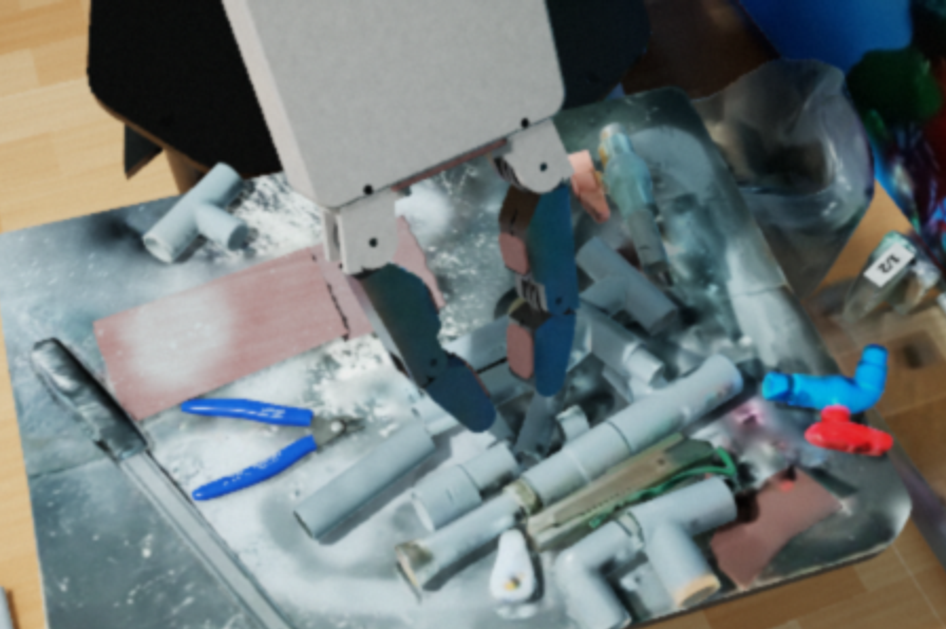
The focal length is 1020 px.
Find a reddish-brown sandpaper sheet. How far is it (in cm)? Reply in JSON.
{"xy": [229, 338], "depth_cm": 72.7}
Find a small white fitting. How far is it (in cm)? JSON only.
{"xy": [507, 585], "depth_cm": 62.5}
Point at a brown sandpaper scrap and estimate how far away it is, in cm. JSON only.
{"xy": [757, 518], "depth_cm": 66.3}
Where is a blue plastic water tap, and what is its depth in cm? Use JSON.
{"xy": [809, 391], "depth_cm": 68.3}
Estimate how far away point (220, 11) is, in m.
0.957
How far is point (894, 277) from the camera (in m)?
1.038
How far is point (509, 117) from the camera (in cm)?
54.4
